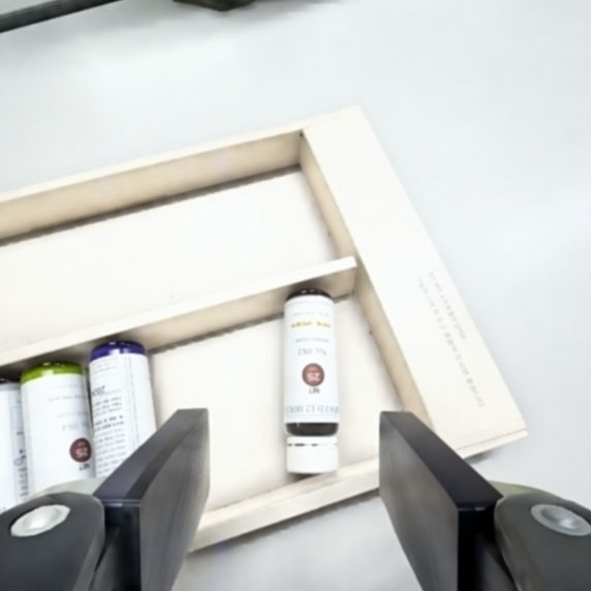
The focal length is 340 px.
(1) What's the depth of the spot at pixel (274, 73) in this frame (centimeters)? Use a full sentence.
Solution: The estimated depth of the spot at pixel (274, 73) from the camera is 25.1 cm.
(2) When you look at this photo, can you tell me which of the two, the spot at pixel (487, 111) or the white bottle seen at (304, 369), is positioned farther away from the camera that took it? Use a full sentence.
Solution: Between the spot at pixel (487, 111) and the white bottle seen at (304, 369), the greater distance from the camera belongs to the spot at pixel (487, 111).
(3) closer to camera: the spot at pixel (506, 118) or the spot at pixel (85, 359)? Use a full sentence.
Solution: In the depth comparison of the spot at pixel (506, 118) and the spot at pixel (85, 359), the closer one is the spot at pixel (85, 359).
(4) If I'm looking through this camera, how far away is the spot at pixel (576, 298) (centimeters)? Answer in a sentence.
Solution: The distance between the camera and the spot at pixel (576, 298) comes out to 18.6 cm.
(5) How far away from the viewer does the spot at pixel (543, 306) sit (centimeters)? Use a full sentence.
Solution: Measured from the camera, the spot at pixel (543, 306) is 18.4 cm away.
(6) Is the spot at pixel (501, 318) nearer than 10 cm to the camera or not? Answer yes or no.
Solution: no
